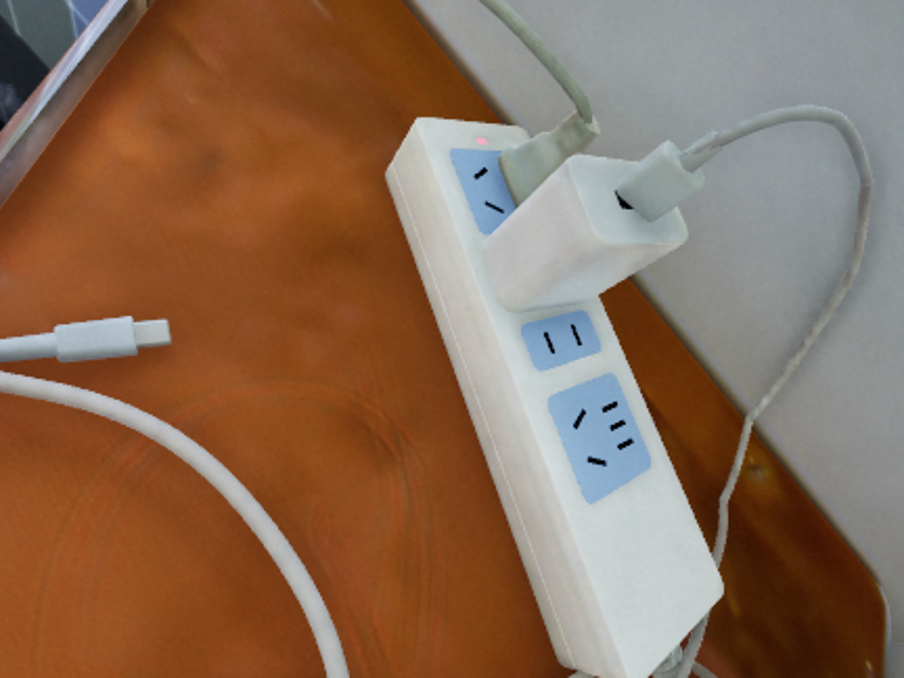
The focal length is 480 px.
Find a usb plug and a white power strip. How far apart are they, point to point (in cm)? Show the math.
Usb plug: pixel (664, 178), depth ≈ 11.8 cm
White power strip: pixel (614, 524), depth ≈ 14.3 cm
Offset across the image ≈ 9.6 cm
Depth offset = 14.3 − 11.8 = 2.5 cm
Total distance = √(offset across the image² + depth offset²) = √(9.6² + 2.5²) = 9.9 cm
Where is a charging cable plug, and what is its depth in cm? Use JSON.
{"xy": [153, 333], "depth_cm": 12.3}
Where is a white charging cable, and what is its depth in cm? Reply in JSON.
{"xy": [273, 545], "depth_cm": 10.5}
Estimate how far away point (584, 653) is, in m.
0.139
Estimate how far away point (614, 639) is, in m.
0.130
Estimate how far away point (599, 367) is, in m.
0.165
